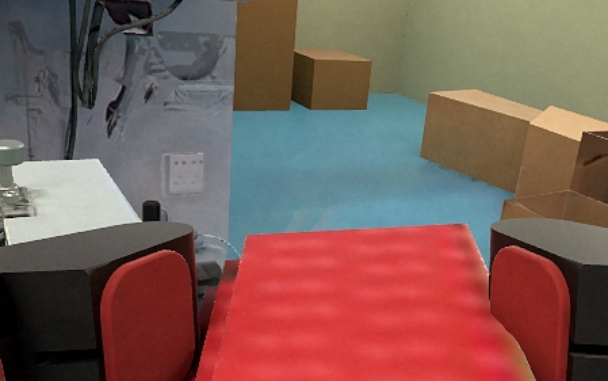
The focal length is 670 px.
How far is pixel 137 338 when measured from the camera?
0.15m

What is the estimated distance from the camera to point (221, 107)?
149.6cm

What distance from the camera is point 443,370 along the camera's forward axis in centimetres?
14.7

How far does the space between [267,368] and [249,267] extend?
0.05 m

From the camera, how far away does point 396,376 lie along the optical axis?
0.15 meters

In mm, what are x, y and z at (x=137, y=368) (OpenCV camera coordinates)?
(-37, 40, 152)

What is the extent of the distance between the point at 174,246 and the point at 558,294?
0.09 metres

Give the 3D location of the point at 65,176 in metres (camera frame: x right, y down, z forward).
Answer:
(-0.158, -0.008, 0.465)

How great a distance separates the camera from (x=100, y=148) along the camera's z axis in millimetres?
1415

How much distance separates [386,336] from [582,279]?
0.160 ft

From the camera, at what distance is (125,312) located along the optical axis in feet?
0.48

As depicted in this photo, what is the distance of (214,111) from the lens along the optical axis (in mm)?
1493

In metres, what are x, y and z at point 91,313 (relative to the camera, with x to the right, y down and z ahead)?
(-0.044, 0.026, 0.143)

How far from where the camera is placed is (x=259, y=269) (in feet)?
0.65

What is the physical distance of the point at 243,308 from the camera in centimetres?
17.9

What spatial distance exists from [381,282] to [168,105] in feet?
4.30
